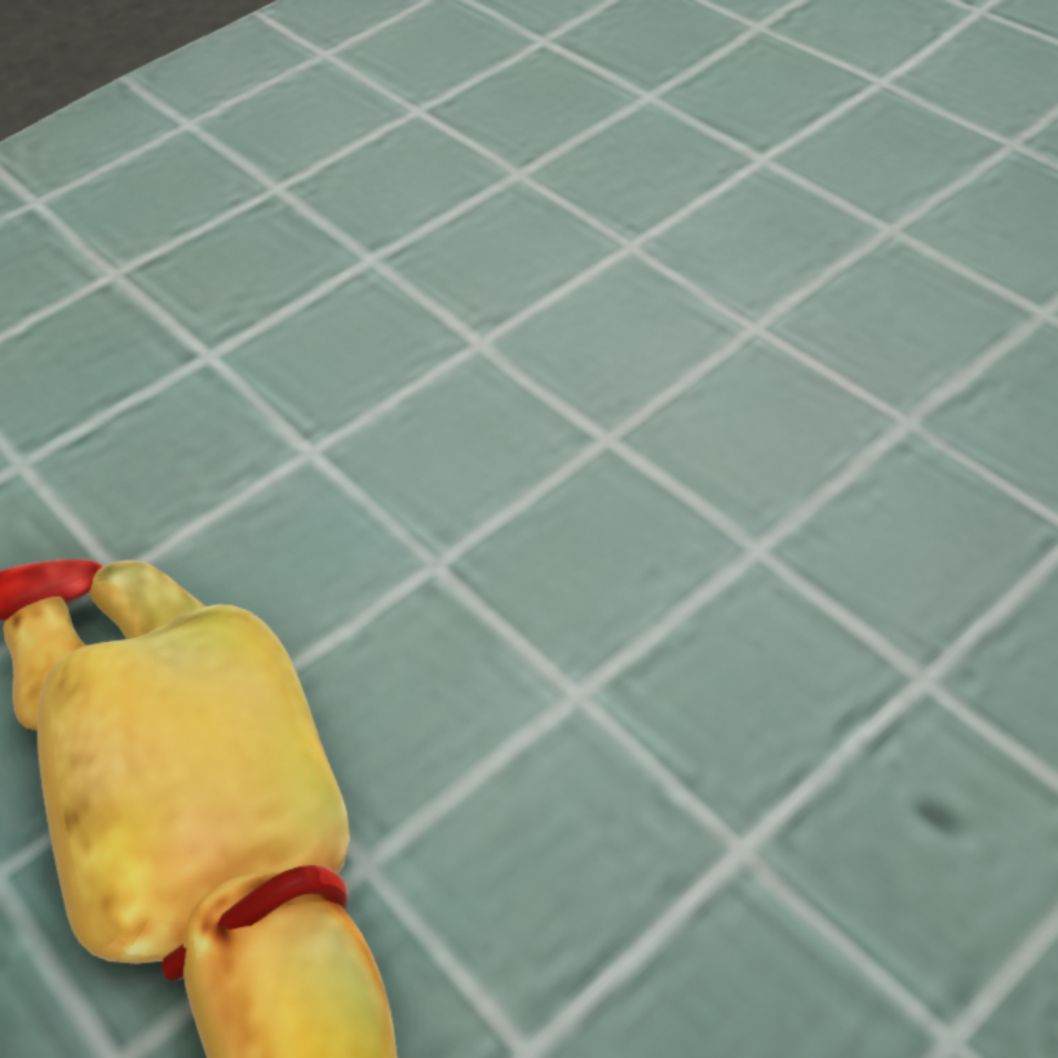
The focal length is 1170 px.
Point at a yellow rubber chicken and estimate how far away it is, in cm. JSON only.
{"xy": [274, 956], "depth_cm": 15.5}
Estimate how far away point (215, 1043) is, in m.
0.155
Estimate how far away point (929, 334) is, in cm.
25.6
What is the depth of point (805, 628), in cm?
21.4
